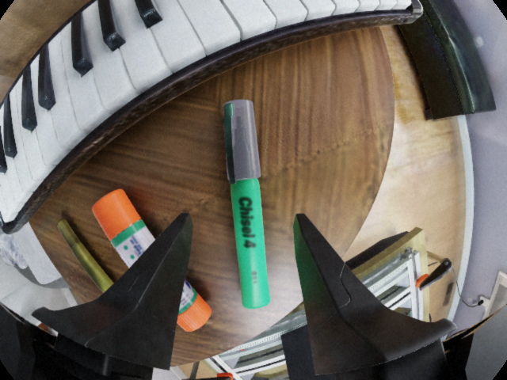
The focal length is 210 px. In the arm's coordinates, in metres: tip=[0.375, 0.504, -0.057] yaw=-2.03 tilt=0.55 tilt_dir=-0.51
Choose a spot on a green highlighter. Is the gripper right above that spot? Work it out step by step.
Green highlighter: pixel (246, 212)
Spot straight below the gripper: (242, 214)
Error right in the image ≈ 0.003 m
Error up in the image ≈ 0.001 m
Image right, in the arm's axes = (cos(yaw), sin(yaw)) = (cos(-2.03), sin(-2.03)) = (-0.443, -0.896)
Image up, in the arm's axes = (-sin(yaw), cos(yaw)) = (0.896, -0.443)
Move = error right × image right + error up × image up = 0.003 × (-0.443, -0.896) + 0.001 × (0.896, -0.443) = (0.000, -0.003) m
Goal = tip + move = (0.375, 0.504) + (0.000, -0.003) = (0.375, 0.501) m
Distance to move = √(0.000² + (-0.003)²) = 0.003 m
Lined up (within 0.02 m)? 0.003 < 0.02, so yes
